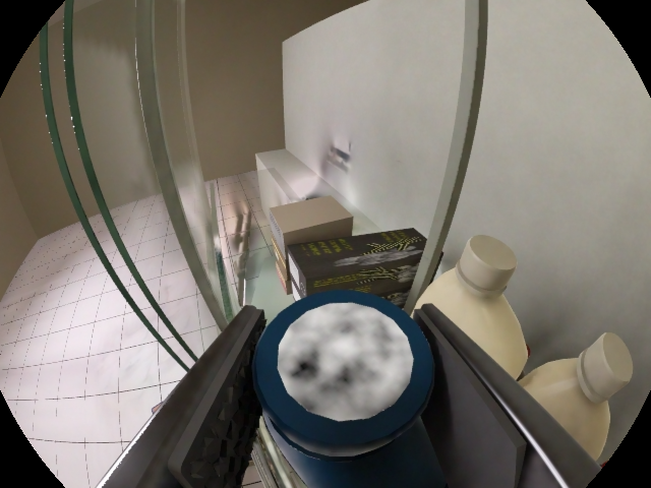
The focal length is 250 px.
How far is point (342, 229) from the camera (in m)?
0.37
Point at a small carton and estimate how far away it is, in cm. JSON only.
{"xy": [339, 222], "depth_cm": 36.0}
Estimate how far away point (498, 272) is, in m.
0.13
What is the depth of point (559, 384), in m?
0.10
